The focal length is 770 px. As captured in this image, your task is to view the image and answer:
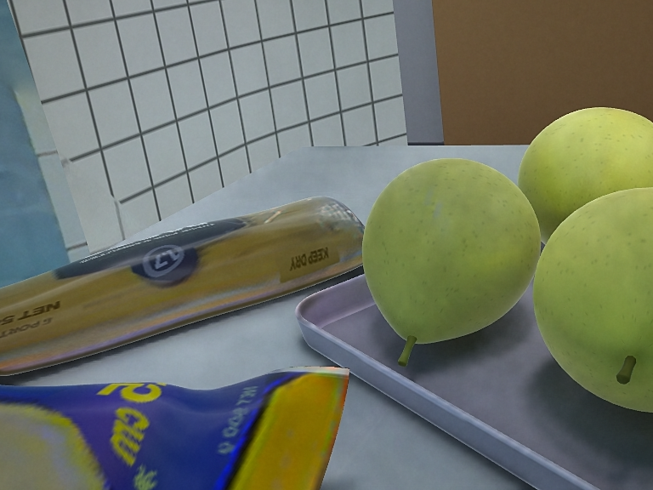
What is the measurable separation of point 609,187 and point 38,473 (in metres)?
0.257

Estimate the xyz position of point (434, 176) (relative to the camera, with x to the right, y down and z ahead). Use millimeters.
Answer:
(43, -28, 310)

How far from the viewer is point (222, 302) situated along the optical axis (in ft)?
1.264

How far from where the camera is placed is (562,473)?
8.72 inches

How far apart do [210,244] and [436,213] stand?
0.147 m

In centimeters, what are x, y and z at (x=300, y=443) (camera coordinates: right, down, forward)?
(-0.7, 5.4, 20.8)

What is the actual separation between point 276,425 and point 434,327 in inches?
4.05

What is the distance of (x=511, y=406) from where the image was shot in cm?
28.0

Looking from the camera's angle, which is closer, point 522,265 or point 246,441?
point 246,441

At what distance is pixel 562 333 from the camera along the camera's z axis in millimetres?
245

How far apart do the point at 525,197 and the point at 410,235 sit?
0.057 m

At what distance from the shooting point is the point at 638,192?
0.251 m

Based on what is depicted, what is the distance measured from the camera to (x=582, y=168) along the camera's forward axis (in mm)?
345

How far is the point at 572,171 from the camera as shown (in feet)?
1.139

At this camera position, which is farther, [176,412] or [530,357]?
[530,357]

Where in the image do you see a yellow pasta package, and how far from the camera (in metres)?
(166, 296), 0.377 metres

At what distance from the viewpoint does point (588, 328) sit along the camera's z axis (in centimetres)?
23.1

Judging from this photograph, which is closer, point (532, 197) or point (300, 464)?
point (300, 464)
